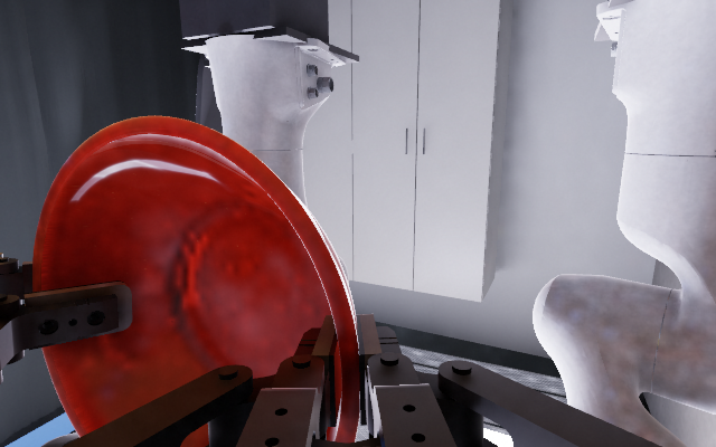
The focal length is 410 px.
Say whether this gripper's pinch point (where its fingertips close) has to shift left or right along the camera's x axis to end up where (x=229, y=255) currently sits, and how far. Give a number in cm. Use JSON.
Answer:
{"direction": "left", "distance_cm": 6.0}

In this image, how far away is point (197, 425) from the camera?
0.298 ft

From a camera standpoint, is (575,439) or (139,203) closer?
(575,439)

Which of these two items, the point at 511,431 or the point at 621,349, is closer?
the point at 511,431

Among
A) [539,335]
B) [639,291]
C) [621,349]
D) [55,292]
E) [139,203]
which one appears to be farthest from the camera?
[539,335]

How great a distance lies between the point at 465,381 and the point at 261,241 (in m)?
0.12

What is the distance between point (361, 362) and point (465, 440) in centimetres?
3.4

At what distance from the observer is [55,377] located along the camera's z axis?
19.0 cm

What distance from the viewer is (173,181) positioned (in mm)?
187

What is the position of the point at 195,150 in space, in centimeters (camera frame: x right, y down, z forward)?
(-6.4, -2.9, 16.1)

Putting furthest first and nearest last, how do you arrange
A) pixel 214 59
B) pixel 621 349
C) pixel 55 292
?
pixel 214 59 > pixel 621 349 > pixel 55 292

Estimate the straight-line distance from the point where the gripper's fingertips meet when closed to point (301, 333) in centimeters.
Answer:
4.7

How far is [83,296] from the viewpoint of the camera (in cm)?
17.5

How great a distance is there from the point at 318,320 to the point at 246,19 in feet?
1.42

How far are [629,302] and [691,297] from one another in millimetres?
55

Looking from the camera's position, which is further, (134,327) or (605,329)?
(605,329)

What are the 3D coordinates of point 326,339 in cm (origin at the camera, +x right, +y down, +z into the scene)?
(-1.0, 3.6, 13.0)

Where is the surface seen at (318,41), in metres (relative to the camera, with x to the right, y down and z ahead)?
(-0.051, -0.234, 0.531)

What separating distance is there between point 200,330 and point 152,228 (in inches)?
2.30

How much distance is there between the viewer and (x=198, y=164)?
0.572 feet

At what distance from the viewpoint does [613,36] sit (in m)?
0.48

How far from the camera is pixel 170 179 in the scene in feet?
0.61

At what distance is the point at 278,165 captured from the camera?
55.6 centimetres

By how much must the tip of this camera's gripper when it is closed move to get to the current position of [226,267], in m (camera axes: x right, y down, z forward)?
(-0.062, -0.023, 0.056)

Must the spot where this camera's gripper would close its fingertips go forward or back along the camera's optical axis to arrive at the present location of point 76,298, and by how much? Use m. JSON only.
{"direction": "forward", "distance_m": 0.024}

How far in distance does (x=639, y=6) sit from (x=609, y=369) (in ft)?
1.08

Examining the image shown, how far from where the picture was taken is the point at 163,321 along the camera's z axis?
0.717ft
